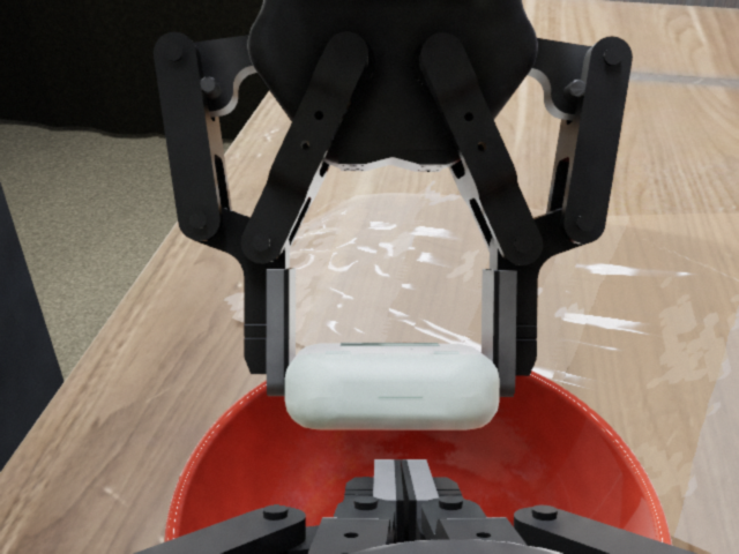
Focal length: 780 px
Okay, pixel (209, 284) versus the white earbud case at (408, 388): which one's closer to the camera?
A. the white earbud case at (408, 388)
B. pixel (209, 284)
A
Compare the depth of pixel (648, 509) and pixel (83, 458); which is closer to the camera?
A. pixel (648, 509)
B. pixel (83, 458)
A
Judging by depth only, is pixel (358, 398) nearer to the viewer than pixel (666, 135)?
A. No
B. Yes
B
